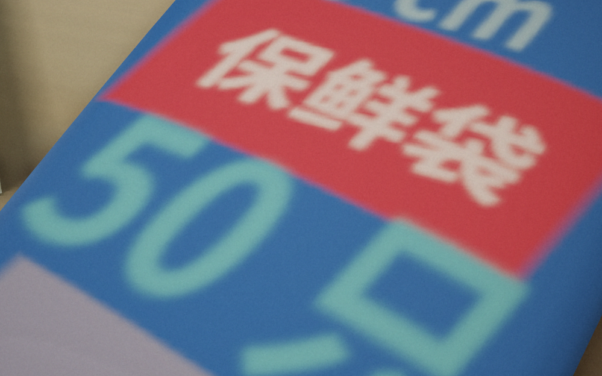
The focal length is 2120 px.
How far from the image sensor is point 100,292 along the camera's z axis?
1.668ft

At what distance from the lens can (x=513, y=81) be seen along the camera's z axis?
528 millimetres

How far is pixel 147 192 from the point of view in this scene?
525 mm

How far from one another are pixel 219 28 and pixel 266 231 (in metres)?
0.072

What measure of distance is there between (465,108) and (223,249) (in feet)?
0.230

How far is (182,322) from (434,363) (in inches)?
2.41

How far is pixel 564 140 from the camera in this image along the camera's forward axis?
1.687 ft

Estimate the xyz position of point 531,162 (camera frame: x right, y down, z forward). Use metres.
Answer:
(0.056, -0.006, 0.511)

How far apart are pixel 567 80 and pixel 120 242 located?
4.62 inches

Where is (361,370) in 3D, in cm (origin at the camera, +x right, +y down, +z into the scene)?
(1.4, 4.1, 48.1)

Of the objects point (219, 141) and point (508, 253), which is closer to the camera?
point (508, 253)

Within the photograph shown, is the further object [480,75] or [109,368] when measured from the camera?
[480,75]

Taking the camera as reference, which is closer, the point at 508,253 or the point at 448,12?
the point at 508,253

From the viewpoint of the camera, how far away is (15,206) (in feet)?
1.754

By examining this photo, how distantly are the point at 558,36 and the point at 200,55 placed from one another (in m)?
0.093

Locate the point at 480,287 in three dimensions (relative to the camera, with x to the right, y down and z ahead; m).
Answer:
(0.042, 0.023, 0.491)

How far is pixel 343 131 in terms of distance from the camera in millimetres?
525

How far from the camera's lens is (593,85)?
52.4 centimetres

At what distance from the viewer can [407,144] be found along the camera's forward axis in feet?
1.704

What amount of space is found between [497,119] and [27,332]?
12.6 cm

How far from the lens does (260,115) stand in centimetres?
53.3
